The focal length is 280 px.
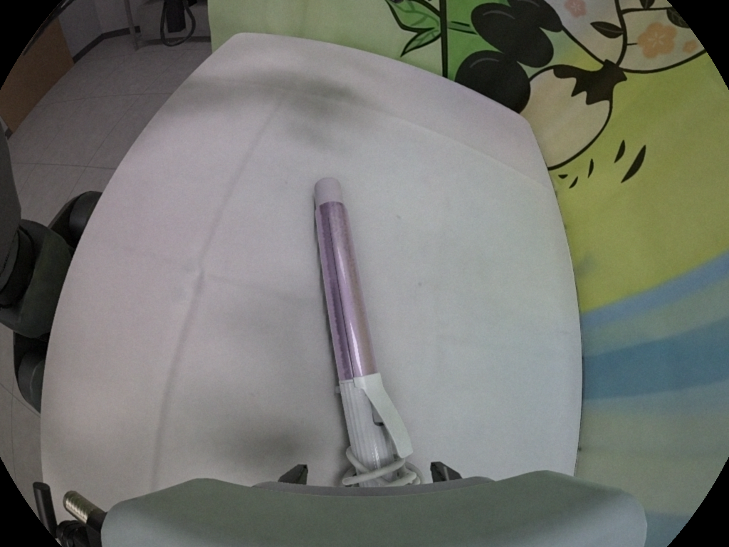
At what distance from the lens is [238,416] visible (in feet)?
0.590

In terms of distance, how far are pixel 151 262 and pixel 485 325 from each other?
0.320 meters

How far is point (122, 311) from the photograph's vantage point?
0.582 ft

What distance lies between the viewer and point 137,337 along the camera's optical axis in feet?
0.576

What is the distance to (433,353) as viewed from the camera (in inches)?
9.31

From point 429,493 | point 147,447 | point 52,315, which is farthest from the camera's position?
point 52,315

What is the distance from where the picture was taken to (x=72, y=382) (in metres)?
0.139

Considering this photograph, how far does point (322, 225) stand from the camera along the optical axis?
0.736 ft

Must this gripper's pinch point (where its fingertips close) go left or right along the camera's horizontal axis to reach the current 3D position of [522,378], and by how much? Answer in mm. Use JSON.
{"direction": "right", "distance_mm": 164}

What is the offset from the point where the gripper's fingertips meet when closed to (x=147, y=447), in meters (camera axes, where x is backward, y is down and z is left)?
(-0.032, 0.043, 0.177)

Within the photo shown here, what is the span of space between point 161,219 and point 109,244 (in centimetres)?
6.3

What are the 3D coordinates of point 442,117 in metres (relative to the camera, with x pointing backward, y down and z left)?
(-0.363, -0.231, -0.116)

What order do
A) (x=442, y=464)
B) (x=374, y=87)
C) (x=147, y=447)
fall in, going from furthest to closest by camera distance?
(x=374, y=87), (x=147, y=447), (x=442, y=464)

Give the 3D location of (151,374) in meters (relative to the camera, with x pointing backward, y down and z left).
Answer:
(-0.170, 0.081, 0.170)

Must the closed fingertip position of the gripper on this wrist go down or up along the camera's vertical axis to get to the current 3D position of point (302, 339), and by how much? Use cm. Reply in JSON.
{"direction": "up", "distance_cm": 4.5}

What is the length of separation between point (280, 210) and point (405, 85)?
12.05 inches

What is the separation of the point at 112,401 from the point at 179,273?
13.0cm

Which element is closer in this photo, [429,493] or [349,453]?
[429,493]

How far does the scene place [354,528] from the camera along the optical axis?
0.048ft

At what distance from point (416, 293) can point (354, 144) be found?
0.594 ft

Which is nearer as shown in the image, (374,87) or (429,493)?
(429,493)

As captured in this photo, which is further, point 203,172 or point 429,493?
point 203,172

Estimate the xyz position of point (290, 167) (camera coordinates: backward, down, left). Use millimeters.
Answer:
(-265, -107, 76)

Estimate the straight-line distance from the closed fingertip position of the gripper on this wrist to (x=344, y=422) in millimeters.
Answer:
89

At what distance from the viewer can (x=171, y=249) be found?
20.7 cm

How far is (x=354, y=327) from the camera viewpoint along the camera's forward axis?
0.193 meters

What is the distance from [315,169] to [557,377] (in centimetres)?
36.1
